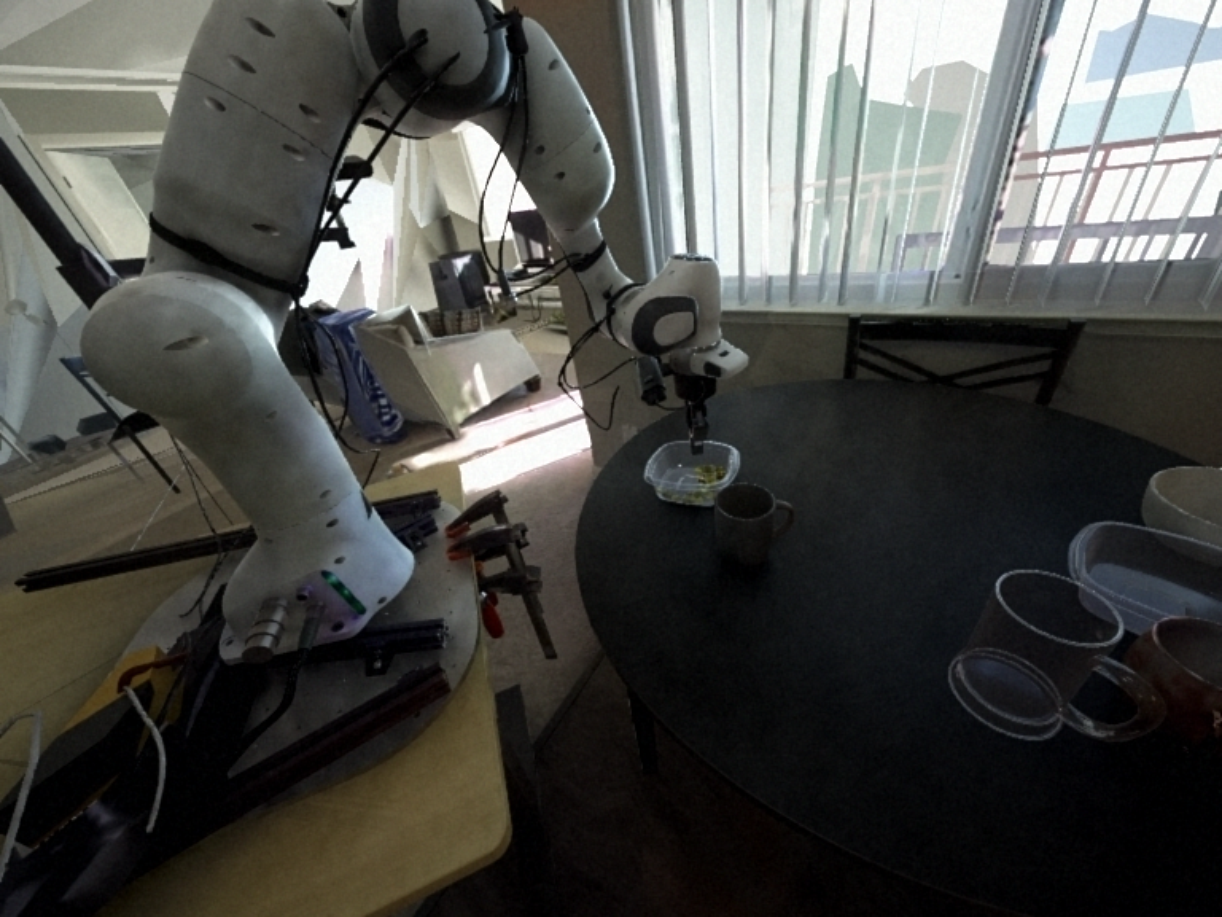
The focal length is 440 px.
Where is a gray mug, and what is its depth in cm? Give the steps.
Location: (734, 511)
Endpoints: (720, 551), (768, 492)
Span in the image = sqrt((768 - 720)^2 + (551 - 492)^2) = 76 px
Physical span ≈ 11.6 cm
Distance = focal length * physical span / span in the image = 440 * 11.6 / 76 = 67.2 cm
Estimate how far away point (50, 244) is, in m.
0.531
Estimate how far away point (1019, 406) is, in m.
0.962
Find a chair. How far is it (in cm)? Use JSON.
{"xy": [899, 330], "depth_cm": 117.3}
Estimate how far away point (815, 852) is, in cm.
96.1
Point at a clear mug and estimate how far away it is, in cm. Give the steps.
Location: (1027, 642)
Endpoints: (1029, 740), (1107, 602)
Span in the image = sqrt((1107 - 1029)^2 + (740 - 602)^2) = 159 px
Physical span ≈ 16.0 cm
Distance = focal length * physical span / span in the image = 440 * 16.0 / 159 = 44.3 cm
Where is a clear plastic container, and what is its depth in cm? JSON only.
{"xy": [673, 472], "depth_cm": 93.3}
